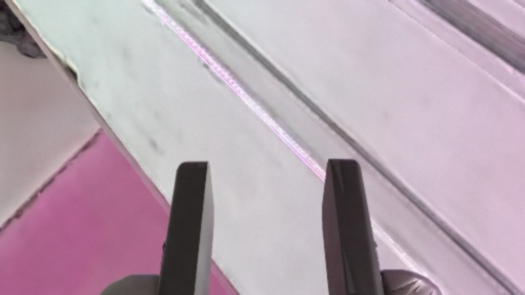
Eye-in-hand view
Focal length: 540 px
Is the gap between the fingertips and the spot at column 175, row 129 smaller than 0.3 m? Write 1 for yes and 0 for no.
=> 1
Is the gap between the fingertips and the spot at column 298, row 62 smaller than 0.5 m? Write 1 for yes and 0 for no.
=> 1
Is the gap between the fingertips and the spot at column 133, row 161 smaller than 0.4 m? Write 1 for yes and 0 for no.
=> 1
